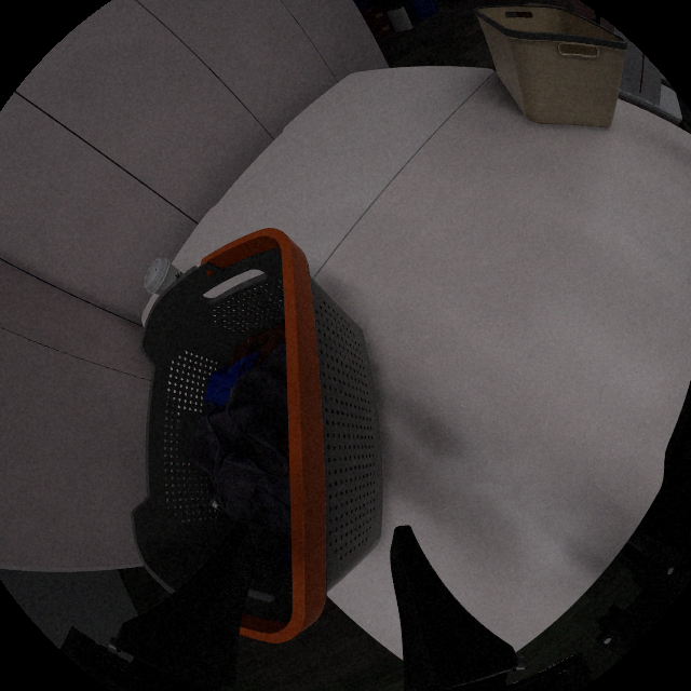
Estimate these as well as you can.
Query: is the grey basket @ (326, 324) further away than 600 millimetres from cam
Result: no
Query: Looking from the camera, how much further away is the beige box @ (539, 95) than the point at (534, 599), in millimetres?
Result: about 111 millimetres
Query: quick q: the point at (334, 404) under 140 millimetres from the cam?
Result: no
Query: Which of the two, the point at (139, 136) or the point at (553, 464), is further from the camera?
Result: the point at (139, 136)
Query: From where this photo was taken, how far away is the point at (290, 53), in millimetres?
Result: about 654 millimetres
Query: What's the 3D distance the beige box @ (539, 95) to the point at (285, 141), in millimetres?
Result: about 718 millimetres
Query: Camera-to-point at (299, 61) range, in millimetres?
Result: about 695 millimetres
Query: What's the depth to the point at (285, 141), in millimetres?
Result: about 731 millimetres
